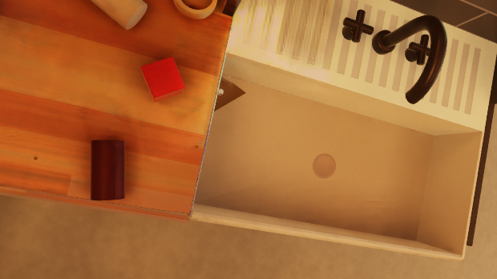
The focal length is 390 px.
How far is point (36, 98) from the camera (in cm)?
33.3
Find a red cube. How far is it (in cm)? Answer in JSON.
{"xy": [165, 70], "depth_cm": 33.9}
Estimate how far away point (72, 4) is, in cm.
34.3
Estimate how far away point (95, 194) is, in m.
0.326
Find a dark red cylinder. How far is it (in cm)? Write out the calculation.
Pixel: (107, 170)
Endpoints: (107, 140), (107, 200)
Size in pixels = 200 − 140 = 60 px
True size ≈ 5.0 cm
Distance = focal length × true size / size in pixels = 390 × 5.0 / 60 = 32.5 cm
